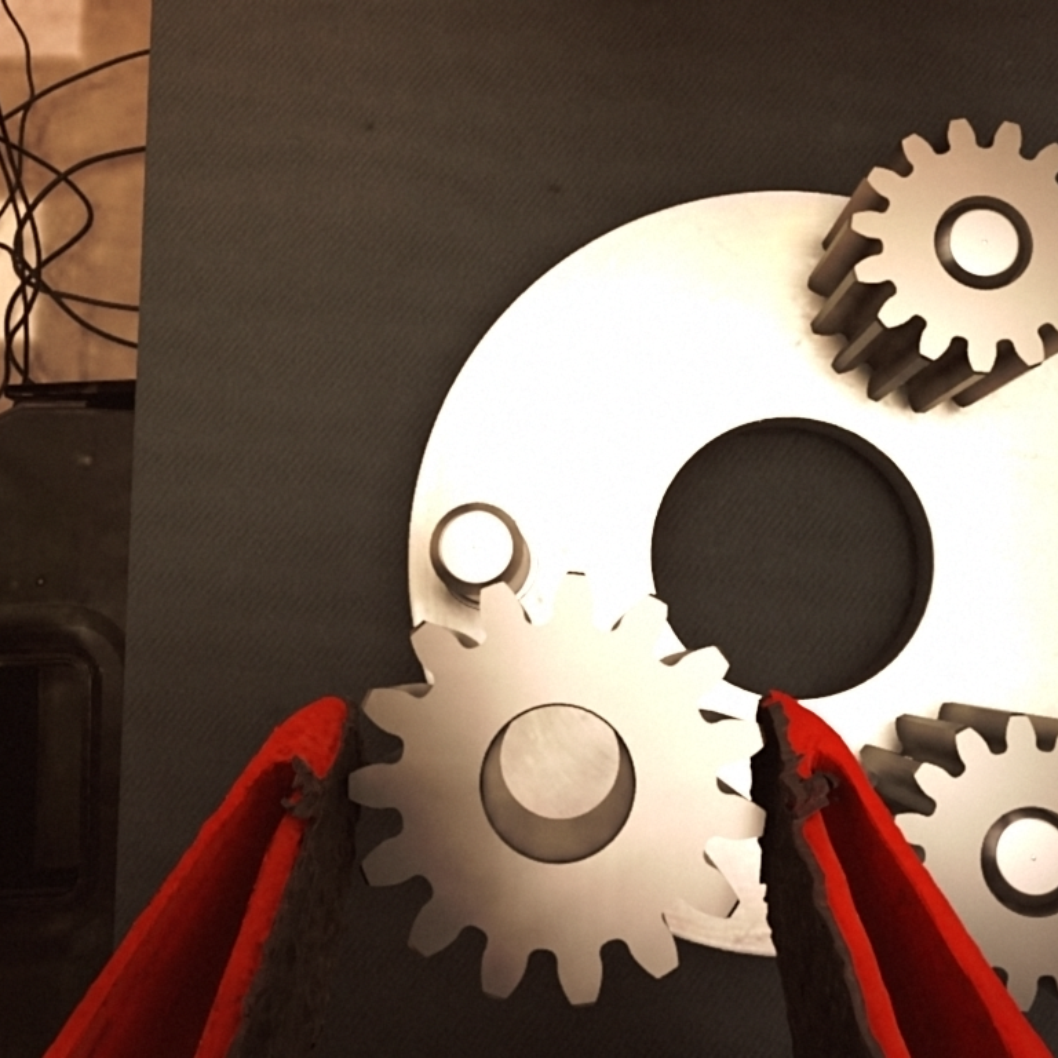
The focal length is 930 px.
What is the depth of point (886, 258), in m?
0.145
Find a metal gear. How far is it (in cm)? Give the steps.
Pixel: (456, 787)
Endpoints: (347, 797), (727, 783)
Span in the image = √((727 - 347)² + (797 - 783)²) = 380 px
Physical span ≈ 3.8 cm
Depth = focal length · physical span / span in the image = 930 · 3.8 / 380 = 9.3 cm
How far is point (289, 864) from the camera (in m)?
0.082
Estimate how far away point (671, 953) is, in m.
0.090
